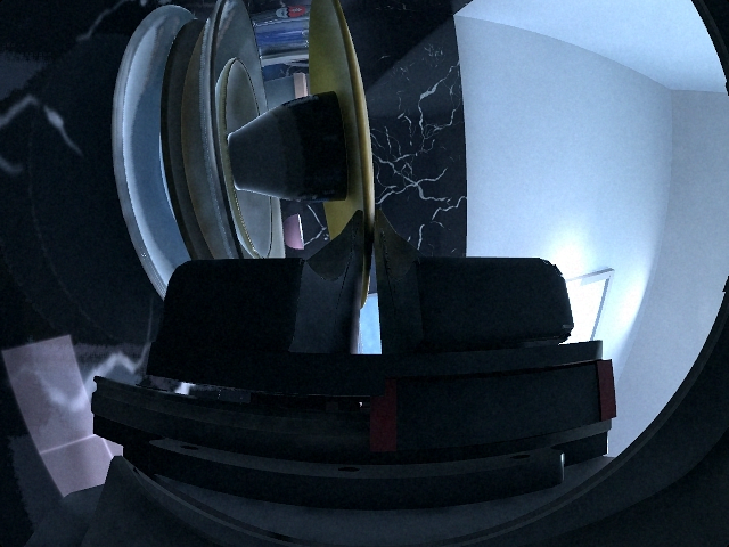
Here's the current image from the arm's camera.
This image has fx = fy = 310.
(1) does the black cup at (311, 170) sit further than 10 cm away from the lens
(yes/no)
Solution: yes
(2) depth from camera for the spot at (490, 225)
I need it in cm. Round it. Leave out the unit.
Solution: 104
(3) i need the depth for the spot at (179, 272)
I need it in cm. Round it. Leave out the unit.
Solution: 4
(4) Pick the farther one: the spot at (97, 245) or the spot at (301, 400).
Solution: spot at (97, 245)
